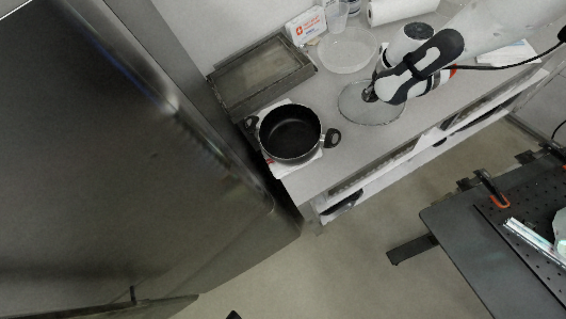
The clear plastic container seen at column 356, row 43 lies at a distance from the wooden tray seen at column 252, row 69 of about 1.7 ft.
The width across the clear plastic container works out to 0.8 ft.
